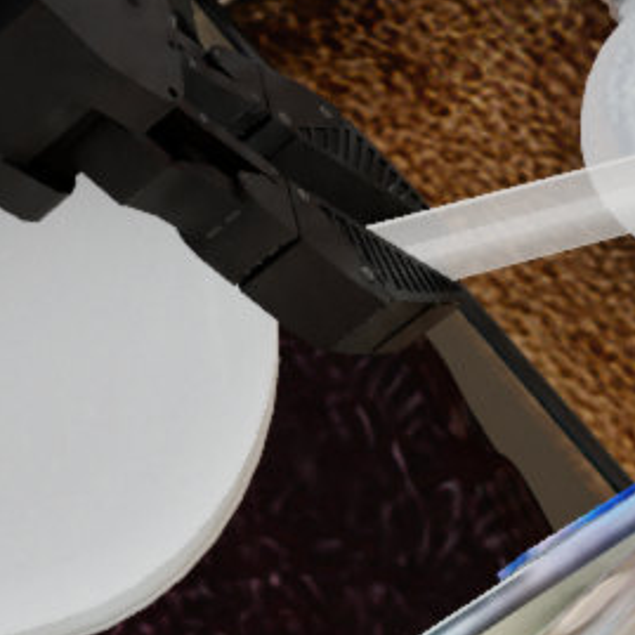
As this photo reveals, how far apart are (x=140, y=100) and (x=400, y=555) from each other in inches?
15.65

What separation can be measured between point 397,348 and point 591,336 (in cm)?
25.2

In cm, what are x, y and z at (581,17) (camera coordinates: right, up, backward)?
(10.0, 11.3, -131.3)

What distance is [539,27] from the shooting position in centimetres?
131.8

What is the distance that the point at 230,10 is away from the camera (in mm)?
1335

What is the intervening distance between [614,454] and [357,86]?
0.610 ft

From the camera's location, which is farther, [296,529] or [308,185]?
[296,529]

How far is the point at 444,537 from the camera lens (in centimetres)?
125.6

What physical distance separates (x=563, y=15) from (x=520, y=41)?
0.063ft

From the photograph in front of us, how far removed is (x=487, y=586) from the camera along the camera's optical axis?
4.101 feet

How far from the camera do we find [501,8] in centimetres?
132.3

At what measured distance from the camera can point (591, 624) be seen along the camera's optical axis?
2.088 ft

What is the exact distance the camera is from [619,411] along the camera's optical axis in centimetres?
122.6

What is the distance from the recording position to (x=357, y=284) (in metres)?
0.954

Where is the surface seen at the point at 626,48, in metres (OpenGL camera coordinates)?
(0.112, 0.098, -1.261)

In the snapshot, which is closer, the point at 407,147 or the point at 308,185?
the point at 308,185

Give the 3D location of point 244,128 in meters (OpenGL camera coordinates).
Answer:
(-0.021, 0.053, -0.980)

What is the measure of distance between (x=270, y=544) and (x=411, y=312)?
289 millimetres

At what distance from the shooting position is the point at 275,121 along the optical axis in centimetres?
97.7
